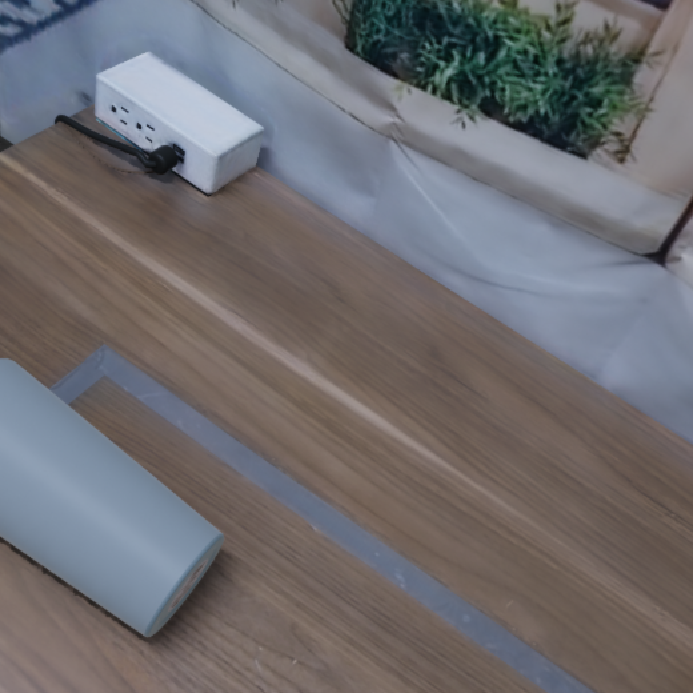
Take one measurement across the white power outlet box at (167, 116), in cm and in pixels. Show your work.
Physical size ~ 15.4 cm
Edges: (100, 72), (248, 170)
Apparent size = sqrt((248 - 100)**2 + (170 - 72)**2) = 178 px
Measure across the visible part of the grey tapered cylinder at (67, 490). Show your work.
Physical size ~ 7.9 cm
Edges: (24, 553), (105, 436)
Apparent size = sqrt((105 - 24)**2 + (553 - 436)**2) = 142 px
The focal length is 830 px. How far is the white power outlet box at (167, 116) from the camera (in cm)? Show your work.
Distance = focal length * physical size / apparent size = 830 * 15.4 / 178 = 71.8 cm
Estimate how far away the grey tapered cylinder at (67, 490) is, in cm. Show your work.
Distance = focal length * physical size / apparent size = 830 * 7.9 / 142 = 46.2 cm
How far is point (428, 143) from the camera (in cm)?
66.5
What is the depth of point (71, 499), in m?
0.46
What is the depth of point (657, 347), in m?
0.67
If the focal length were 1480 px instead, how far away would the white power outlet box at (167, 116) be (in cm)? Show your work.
Distance = focal length * physical size / apparent size = 1480 * 15.4 / 178 = 128.0 cm
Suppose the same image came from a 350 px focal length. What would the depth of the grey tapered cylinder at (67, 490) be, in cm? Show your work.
Distance = focal length * physical size / apparent size = 350 * 7.9 / 142 = 19.5 cm
